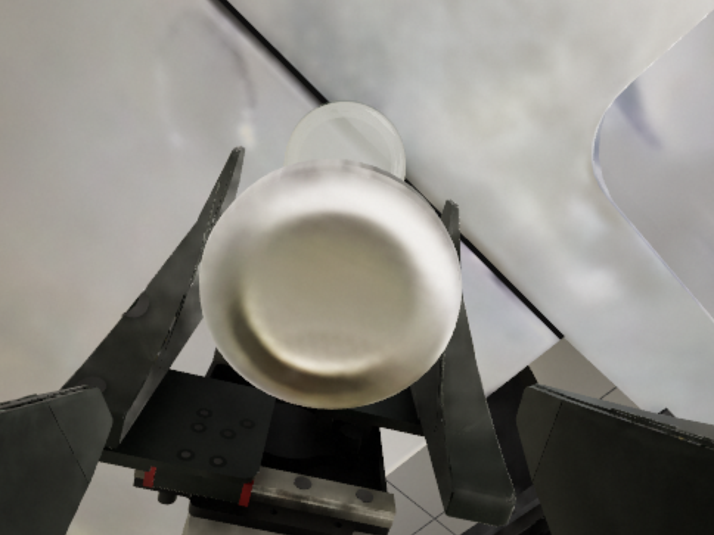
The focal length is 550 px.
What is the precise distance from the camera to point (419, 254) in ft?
0.41

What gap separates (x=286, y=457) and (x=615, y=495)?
13.6cm

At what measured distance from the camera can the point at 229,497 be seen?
6.31 inches

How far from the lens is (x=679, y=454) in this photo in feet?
0.21

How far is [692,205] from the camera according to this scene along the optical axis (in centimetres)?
51.0

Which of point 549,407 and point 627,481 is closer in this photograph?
point 627,481

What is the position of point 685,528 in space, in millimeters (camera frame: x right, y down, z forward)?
(37, 30, 62)

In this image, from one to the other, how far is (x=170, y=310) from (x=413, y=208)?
0.329 ft

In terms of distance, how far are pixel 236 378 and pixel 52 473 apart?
5.73 inches

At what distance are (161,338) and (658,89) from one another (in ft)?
1.54

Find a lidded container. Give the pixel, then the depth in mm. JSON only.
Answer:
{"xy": [369, 280], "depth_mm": 131}

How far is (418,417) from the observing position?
21.4cm

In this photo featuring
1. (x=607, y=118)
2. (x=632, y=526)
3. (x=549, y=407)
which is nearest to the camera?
(x=632, y=526)

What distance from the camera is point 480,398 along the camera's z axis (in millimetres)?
190

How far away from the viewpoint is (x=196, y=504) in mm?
160

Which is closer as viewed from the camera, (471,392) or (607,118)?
(471,392)

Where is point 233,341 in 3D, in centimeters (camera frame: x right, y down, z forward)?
(-3.0, 1.8, 13.5)

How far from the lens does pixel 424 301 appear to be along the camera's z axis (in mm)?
132
